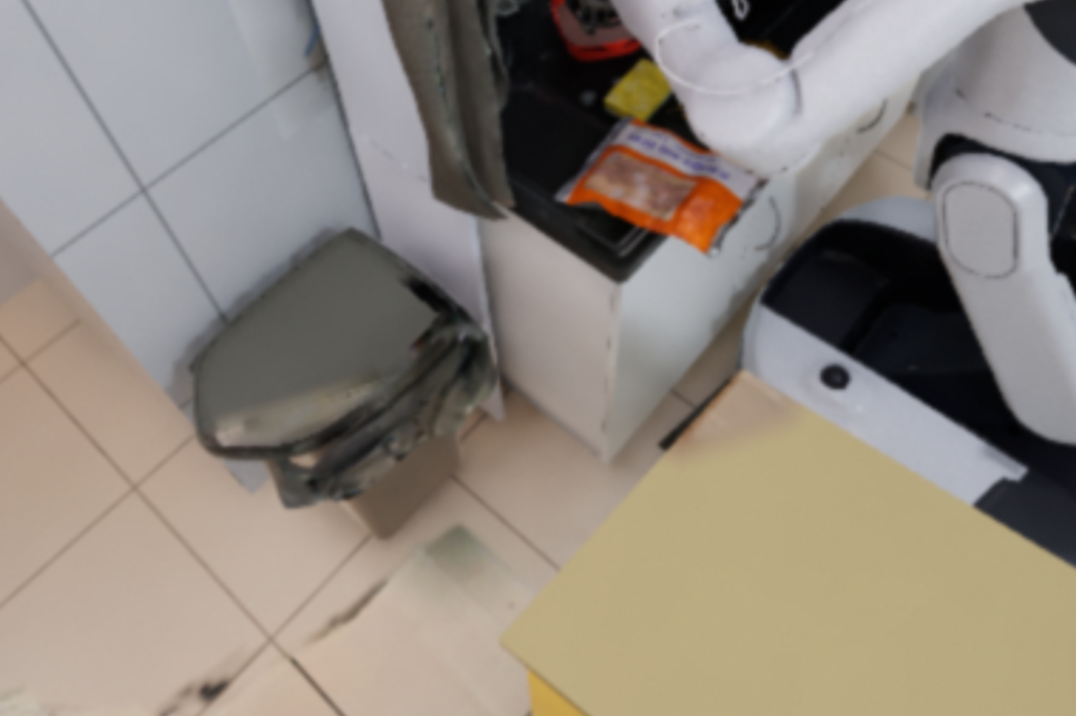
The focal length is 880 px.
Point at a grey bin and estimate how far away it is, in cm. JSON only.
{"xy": [370, 438], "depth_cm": 125.6}
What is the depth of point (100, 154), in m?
1.06
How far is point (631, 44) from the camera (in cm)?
130.3
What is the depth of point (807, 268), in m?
1.74
